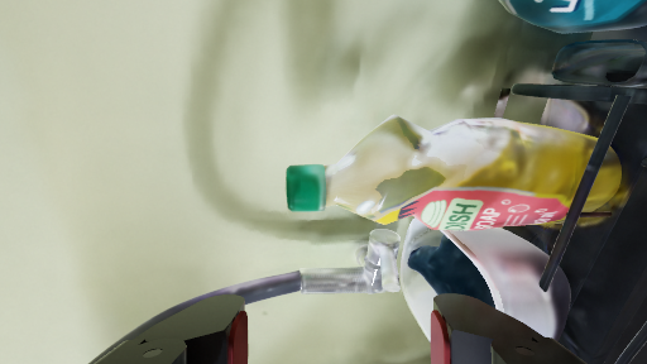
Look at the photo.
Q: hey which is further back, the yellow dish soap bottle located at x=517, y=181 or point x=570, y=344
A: Point x=570, y=344.
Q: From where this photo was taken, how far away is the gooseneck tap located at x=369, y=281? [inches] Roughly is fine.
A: 11 in.
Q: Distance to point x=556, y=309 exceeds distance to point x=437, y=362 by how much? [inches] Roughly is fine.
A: 2 in.
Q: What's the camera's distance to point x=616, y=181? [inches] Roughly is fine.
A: 7 in.
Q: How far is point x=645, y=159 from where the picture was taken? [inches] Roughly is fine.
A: 7 in.
